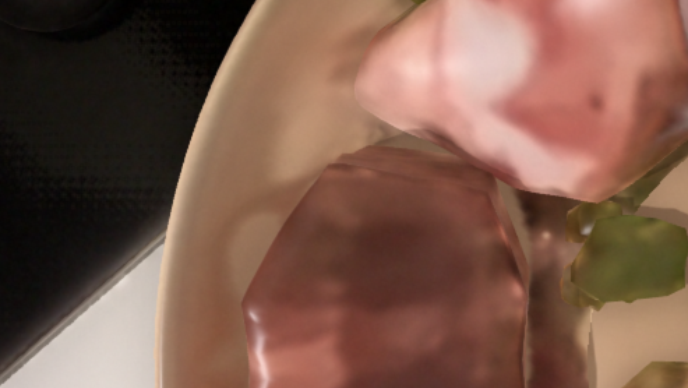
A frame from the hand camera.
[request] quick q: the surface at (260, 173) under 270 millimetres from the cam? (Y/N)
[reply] Y
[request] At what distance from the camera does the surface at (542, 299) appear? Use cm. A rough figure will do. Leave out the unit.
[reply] 21
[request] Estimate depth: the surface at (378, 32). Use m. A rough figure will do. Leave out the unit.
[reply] 0.20
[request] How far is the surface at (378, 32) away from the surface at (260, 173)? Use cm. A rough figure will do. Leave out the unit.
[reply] 3
